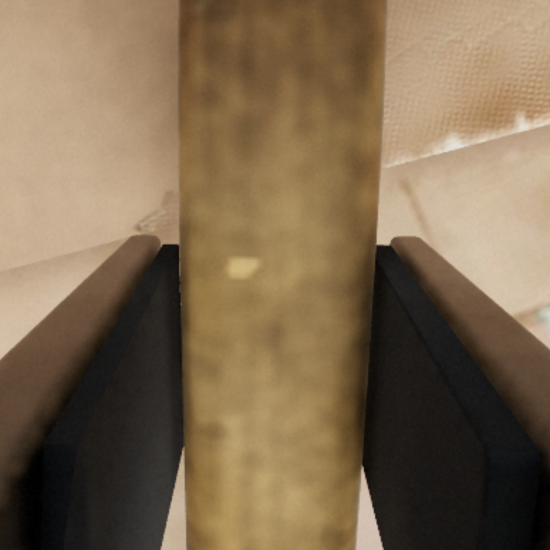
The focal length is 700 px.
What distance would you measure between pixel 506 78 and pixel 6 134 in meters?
0.101

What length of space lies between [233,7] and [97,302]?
0.102ft

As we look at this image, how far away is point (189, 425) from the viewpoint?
0.281 ft

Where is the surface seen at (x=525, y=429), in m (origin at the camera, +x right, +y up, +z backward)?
(0.015, -0.009, -0.043)

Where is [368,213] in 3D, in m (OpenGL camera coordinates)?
(0.010, 0.007, -0.077)

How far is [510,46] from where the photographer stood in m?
0.138

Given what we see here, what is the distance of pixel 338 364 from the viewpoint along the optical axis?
0.081 metres

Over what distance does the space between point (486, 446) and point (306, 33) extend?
4.5cm

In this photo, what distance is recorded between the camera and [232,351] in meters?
0.080

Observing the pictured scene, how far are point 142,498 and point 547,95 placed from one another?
0.381 ft

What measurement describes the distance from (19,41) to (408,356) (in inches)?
4.34

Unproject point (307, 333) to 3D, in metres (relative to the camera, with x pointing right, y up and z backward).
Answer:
(0.004, -0.007, -0.079)

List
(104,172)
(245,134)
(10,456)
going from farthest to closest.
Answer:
(104,172) > (245,134) > (10,456)

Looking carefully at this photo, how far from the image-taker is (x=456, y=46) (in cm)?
13.8

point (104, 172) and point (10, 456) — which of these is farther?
point (104, 172)

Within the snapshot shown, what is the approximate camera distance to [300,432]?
0.083 meters

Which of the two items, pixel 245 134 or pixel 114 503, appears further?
pixel 245 134

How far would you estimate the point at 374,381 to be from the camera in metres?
0.082

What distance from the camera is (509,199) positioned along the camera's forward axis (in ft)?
0.542

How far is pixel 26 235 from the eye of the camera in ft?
0.484

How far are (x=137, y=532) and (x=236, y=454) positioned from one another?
2.6 centimetres

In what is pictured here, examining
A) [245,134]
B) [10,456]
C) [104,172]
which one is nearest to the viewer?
[10,456]

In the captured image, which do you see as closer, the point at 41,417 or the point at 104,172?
the point at 41,417
